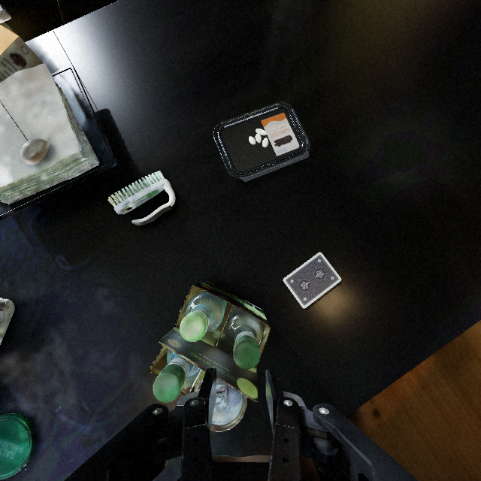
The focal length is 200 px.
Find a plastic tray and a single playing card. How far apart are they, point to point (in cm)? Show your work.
Plastic tray: pixel (288, 131), depth ≈ 40.5 cm
Single playing card: pixel (307, 281), depth ≈ 36.1 cm
Offset across the image ≈ 29.4 cm
Depth offset = 40.5 − 36.1 = 4.4 cm
Straight-line distance = √(offset across the image² + depth offset²) = √(29.4² + 4.4²) = 29.7 cm
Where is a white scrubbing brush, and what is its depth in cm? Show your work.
Location: (128, 202)
Edges: (121, 214), (170, 185)
Size in pixels = √((170 − 121)² + (214 − 185)²) = 57 px
True size ≈ 10.2 cm
Depth = focal length × true size ÷ size in pixels = 200 × 10.2 ÷ 57 = 35.8 cm
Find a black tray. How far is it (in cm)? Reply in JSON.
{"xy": [102, 147], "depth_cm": 35.6}
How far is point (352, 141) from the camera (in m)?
0.407
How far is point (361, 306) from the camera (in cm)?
35.7
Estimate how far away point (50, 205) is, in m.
0.379
